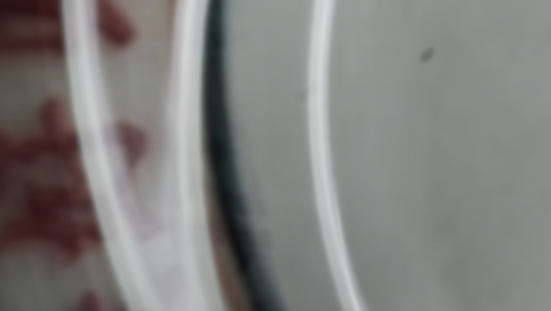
Q1. the depth at the spot at pixel (221, 213) (cm)? No need to be exact.
A1. 8

Q2. How far is the spot at pixel (275, 15) from where the picture was taken (cm)? No need to be exact.
A2. 7

Q3. Camera distance of the spot at pixel (107, 261) (cm)? No need to be exact.
A3. 8

Q4. The spot at pixel (134, 200) is how far from the camera (cm)? No need to be exact.
A4. 7

Q5. I want to know how far the spot at pixel (275, 15) is from the spot at pixel (502, 89). Give it in cm. No need to be exact.
A5. 2

Q6. Estimate the distance from the camera to the spot at pixel (324, 225). Give it in cm. No need to be exact.
A6. 8

